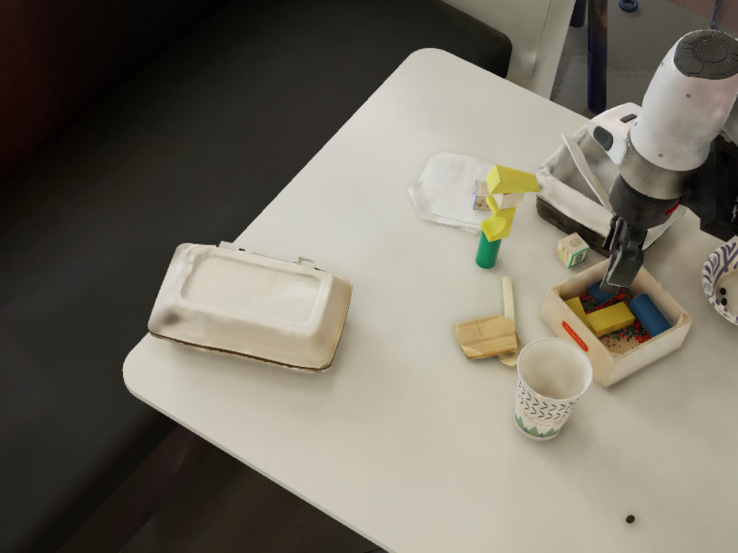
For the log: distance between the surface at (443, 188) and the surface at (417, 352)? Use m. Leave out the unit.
0.28
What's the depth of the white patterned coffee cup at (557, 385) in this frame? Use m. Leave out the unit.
1.51
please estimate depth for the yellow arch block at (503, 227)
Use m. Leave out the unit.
1.60
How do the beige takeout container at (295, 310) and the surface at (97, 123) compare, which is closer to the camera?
beige takeout container at (295, 310)
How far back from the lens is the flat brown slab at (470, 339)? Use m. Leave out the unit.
1.58
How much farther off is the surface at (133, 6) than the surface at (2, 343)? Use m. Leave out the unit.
0.28
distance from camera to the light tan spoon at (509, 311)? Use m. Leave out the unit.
1.61
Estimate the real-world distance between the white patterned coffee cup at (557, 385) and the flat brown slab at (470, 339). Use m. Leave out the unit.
0.13
